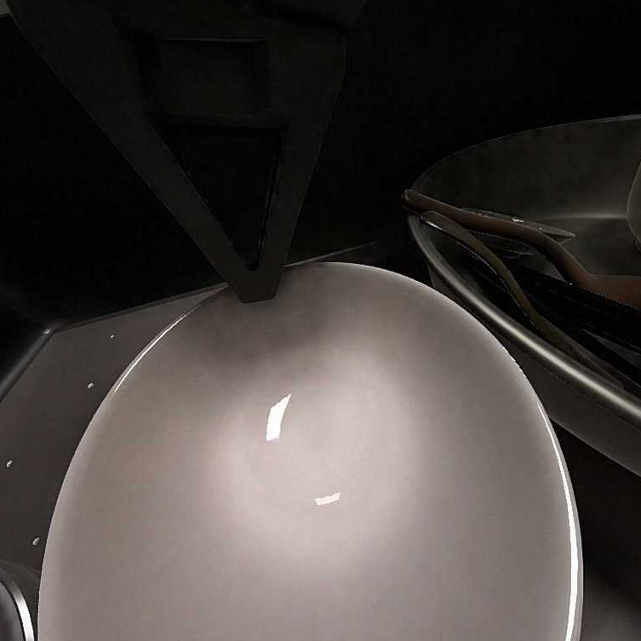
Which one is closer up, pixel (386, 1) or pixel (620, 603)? pixel (620, 603)
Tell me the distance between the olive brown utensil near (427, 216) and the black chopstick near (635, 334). 9.7 centimetres
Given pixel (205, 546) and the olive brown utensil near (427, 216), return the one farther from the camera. the olive brown utensil near (427, 216)
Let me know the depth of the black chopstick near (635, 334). 8.7 centimetres
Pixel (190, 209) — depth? 6.6 centimetres
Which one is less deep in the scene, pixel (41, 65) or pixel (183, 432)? pixel (183, 432)
